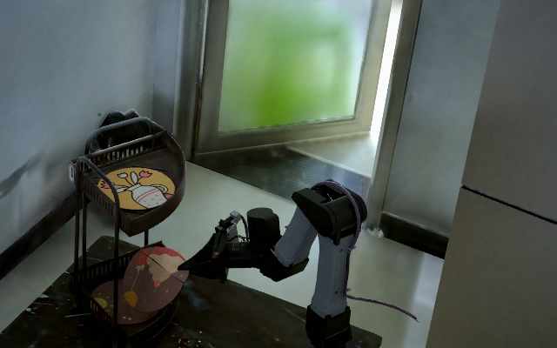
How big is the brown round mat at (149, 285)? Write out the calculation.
Actual size ≈ 15.1 cm
Edge pixels: (137, 309), (170, 248)
Apparent size = √((170 - 137)² + (309 - 248)²) = 69 px
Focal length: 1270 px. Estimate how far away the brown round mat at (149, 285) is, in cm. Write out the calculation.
Distance = focal length · actual size / apparent size = 1270 · 15.1 / 69 = 277.9 cm
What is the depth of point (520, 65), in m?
3.02
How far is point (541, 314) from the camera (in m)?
3.32
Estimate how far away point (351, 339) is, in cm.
263.7
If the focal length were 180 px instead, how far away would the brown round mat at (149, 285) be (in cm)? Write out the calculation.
Distance = focal length · actual size / apparent size = 180 · 15.1 / 69 = 39.4 cm
